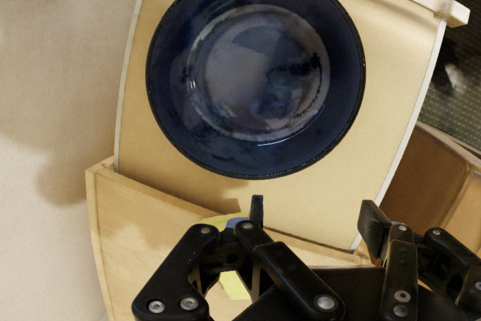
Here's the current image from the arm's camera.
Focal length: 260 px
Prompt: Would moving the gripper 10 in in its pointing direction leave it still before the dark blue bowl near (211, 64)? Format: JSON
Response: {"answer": false}

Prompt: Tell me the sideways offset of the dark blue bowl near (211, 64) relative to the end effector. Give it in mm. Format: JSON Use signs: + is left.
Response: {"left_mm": 89}

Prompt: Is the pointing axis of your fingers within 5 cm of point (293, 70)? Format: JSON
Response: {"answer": false}

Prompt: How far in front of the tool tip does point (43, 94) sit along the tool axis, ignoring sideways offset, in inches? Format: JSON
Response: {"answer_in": 5.1}

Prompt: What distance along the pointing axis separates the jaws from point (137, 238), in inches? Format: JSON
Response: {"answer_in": 4.8}

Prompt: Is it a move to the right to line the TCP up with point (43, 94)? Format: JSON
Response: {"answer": false}

